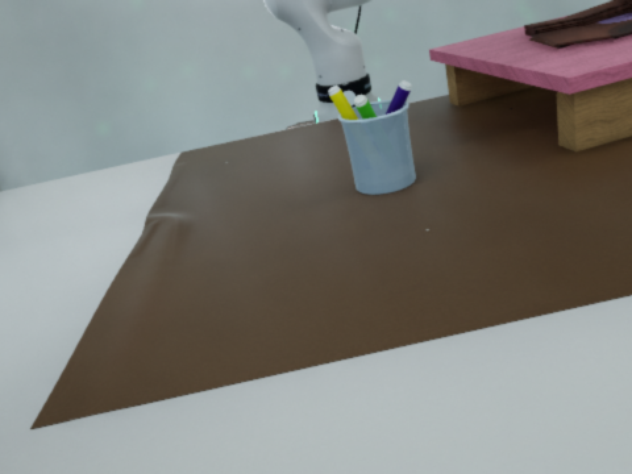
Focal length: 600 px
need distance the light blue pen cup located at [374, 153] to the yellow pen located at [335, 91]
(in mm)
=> 91 millimetres
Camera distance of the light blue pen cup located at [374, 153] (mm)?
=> 745 millimetres
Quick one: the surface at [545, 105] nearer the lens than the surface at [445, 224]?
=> no
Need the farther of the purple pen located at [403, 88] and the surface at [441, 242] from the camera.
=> the purple pen located at [403, 88]
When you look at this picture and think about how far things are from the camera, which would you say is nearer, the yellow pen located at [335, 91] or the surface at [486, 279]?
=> the surface at [486, 279]
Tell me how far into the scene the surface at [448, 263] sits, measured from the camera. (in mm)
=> 565 millimetres
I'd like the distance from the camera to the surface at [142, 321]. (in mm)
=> 587 millimetres
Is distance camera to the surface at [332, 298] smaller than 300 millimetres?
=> no
